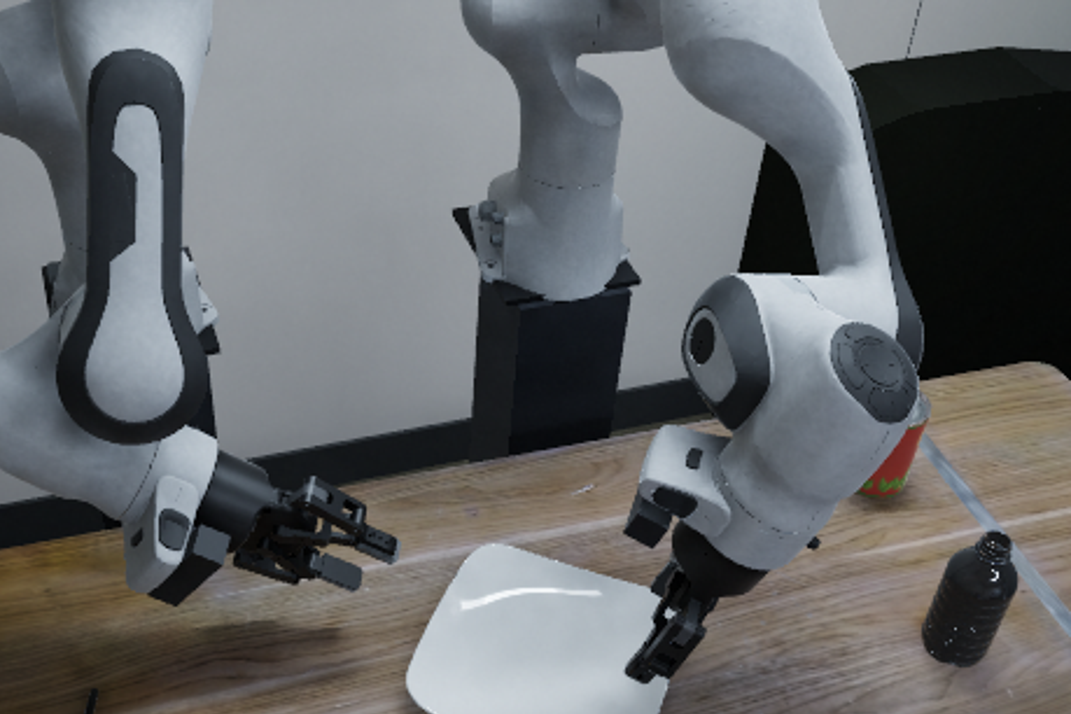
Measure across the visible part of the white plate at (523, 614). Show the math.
Actual size ≈ 21.0 cm
Edge pixels: (429, 624), (664, 695)
Size in pixels = √((664 − 429)² + (695 − 624)²) = 245 px
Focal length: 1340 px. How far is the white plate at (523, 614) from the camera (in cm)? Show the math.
Depth = focal length × actual size ÷ size in pixels = 1340 × 21.0 ÷ 245 = 114.9 cm
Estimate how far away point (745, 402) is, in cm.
90.6
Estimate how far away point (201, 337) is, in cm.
147.1
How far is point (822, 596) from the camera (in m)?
1.237
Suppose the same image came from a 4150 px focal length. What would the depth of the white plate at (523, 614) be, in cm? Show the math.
Depth = focal length × actual size ÷ size in pixels = 4150 × 21.0 ÷ 245 = 355.7 cm
